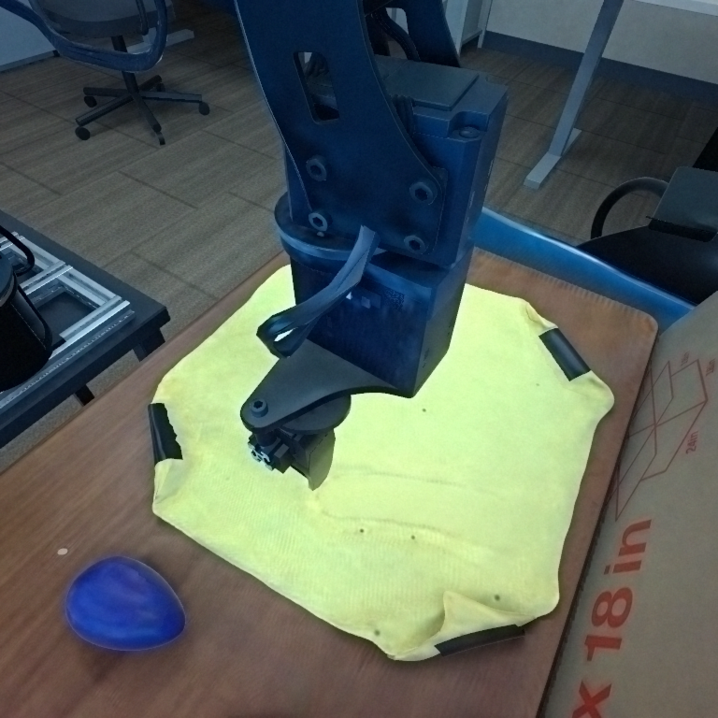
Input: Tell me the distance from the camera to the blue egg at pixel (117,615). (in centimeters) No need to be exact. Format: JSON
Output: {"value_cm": 21}
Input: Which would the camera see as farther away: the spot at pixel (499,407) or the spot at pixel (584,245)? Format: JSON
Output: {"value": "spot at pixel (584,245)"}
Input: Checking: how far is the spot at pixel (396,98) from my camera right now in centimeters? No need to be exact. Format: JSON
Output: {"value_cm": 9}
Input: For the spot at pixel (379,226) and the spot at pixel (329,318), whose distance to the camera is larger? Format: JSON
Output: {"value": "spot at pixel (329,318)"}
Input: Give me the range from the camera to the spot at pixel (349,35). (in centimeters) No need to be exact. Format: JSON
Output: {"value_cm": 8}
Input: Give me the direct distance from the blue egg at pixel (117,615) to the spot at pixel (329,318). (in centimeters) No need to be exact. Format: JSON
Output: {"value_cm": 18}
